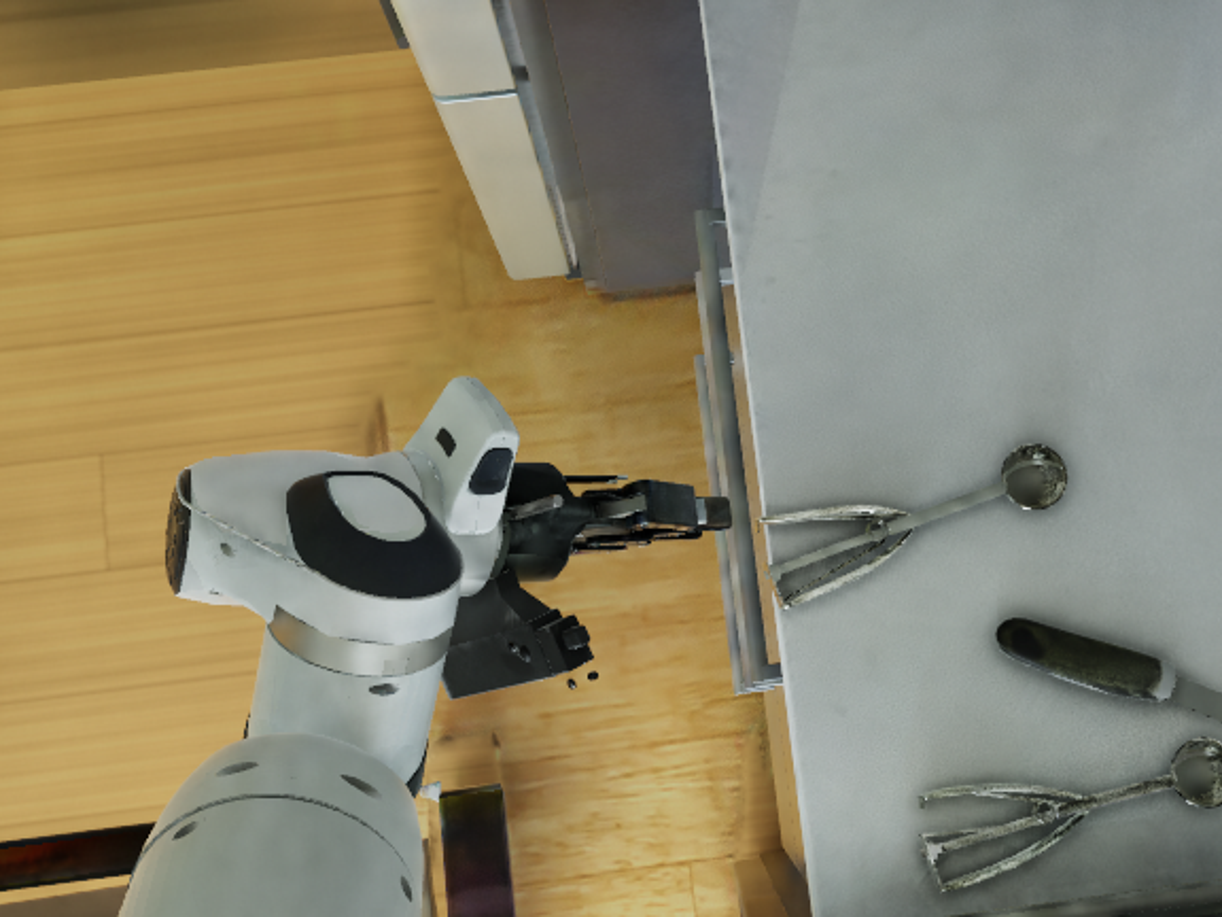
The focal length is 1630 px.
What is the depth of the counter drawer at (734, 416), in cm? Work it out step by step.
Actual size ~ 33.2 cm
Edge pixels: (709, 208), (767, 681)
Size in pixels = sqrt((767 - 709)**2 + (681 - 208)**2) = 477 px
Depth = focal length * actual size / size in pixels = 1630 * 33.2 / 477 = 113.5 cm
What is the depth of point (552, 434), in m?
1.958
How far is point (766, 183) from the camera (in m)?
1.080
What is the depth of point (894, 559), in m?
1.043
